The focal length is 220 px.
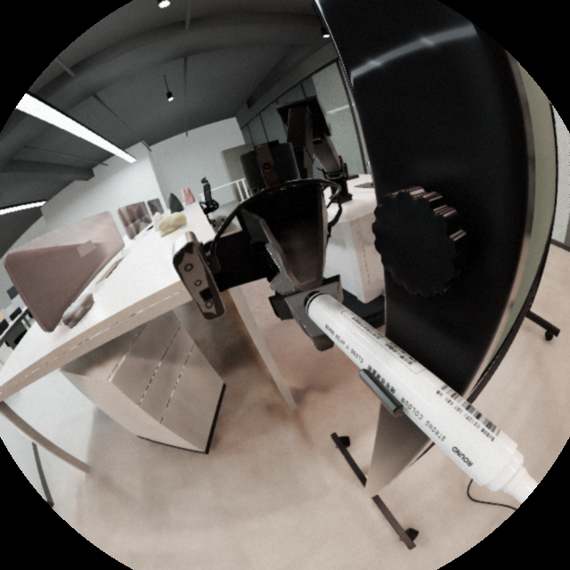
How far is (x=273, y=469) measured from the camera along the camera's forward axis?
65.3 centimetres

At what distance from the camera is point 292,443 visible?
0.741 meters

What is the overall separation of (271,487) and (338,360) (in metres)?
0.677

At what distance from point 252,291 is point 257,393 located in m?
0.967

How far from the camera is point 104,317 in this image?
0.434 metres

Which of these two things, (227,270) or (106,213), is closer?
(227,270)

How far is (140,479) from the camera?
2.017 ft

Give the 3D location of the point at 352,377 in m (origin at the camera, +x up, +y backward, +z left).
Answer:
(-0.427, -0.939, -0.312)

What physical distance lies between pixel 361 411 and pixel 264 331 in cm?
77.5

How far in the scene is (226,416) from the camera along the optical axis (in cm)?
91.2

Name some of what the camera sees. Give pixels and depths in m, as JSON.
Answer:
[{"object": "marker pen", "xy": [411, 389], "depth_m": 0.054}]

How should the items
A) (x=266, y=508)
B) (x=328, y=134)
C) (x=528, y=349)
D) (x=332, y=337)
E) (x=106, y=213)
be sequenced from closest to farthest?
(x=332, y=337) → (x=328, y=134) → (x=266, y=508) → (x=528, y=349) → (x=106, y=213)

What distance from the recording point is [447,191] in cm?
3.4

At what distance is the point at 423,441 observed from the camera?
0.076 m

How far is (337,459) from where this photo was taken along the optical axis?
63.7cm

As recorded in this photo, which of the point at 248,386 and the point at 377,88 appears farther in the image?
the point at 248,386

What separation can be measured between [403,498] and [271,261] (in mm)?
882

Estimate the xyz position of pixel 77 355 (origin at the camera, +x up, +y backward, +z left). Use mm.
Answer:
(-200, -412, 585)
